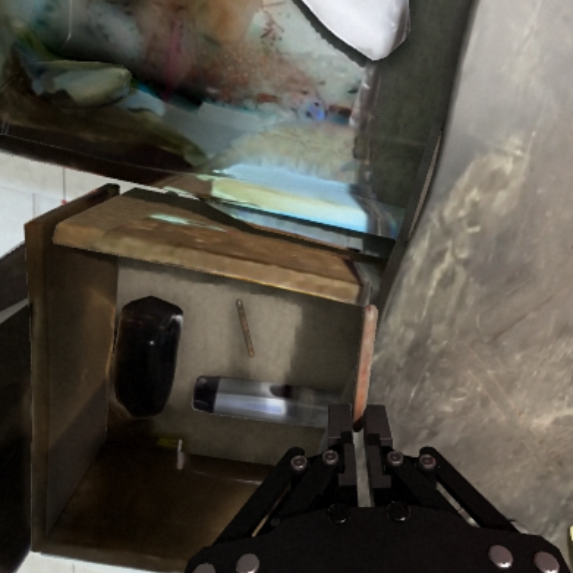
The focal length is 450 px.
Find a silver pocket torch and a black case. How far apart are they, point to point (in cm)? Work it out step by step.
Silver pocket torch: pixel (244, 403), depth ≈ 33.4 cm
Black case: pixel (160, 328), depth ≈ 30.6 cm
Gap in the image plane ≈ 7.9 cm
Depth gap = 33.4 - 30.6 = 2.8 cm
Distance = sqrt(gap in the image plane^2 + depth gap^2) = sqrt(7.9^2 + 2.8^2) = 8.4 cm
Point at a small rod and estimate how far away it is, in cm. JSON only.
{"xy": [361, 371], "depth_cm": 15.7}
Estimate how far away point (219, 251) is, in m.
0.220
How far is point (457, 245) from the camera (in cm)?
19.6
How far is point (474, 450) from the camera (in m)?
0.235
